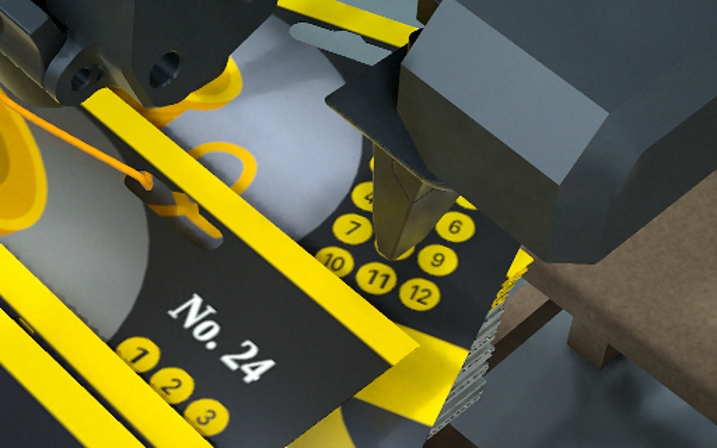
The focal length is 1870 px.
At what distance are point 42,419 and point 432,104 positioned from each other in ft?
0.319

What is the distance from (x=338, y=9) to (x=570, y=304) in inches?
18.06

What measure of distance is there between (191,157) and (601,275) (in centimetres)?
50.4

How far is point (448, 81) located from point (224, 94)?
13.7 cm

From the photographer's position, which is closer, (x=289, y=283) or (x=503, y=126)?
(x=503, y=126)

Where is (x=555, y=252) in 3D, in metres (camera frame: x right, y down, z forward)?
(0.030, 0.004, 0.286)

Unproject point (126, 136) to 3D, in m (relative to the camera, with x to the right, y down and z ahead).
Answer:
(-0.048, -0.018, 0.387)

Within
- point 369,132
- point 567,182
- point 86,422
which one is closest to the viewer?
point 567,182

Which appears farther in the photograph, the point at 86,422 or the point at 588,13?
the point at 86,422

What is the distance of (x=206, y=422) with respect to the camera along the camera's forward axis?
340 mm

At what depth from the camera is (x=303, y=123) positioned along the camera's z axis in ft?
1.342

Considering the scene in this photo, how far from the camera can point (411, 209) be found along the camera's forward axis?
0.352 metres

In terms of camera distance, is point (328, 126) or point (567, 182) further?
point (328, 126)

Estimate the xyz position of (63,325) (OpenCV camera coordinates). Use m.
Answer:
(-0.055, 0.019, 0.349)

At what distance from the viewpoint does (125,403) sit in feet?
1.111

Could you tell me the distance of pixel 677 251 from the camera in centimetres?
87.7

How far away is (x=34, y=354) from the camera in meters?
0.342

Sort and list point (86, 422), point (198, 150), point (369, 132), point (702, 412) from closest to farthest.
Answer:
point (369, 132) < point (86, 422) < point (198, 150) < point (702, 412)

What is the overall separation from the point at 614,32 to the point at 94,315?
12.4cm

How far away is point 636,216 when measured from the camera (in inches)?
11.34

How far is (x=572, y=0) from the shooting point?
0.286m

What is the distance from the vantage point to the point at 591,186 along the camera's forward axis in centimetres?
27.5

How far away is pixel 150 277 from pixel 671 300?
0.530 meters
